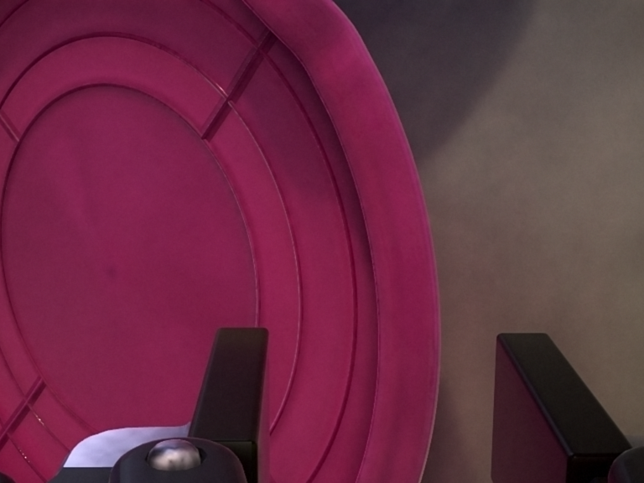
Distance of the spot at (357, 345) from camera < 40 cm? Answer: Yes.
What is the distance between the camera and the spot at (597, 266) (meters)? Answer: 0.193 m.
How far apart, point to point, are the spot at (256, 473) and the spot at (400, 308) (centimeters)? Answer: 6.4 cm.
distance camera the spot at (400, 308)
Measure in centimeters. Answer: 15.2 cm.
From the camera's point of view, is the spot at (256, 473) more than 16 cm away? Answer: No.
